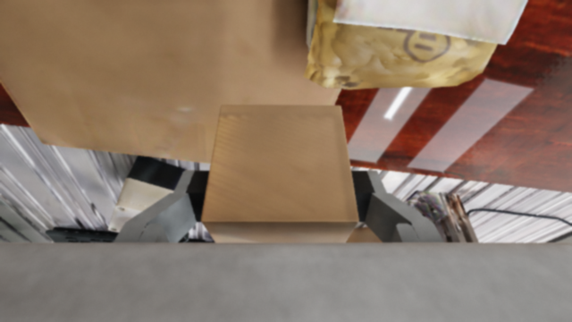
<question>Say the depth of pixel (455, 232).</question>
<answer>14 inches</answer>
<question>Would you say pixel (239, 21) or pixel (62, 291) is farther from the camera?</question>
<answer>pixel (239, 21)</answer>
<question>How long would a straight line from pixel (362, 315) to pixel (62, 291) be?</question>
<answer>3 inches</answer>
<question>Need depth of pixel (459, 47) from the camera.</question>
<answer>6 inches</answer>
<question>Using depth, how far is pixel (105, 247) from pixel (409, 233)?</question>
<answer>4 inches</answer>
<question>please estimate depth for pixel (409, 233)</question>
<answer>4 inches</answer>
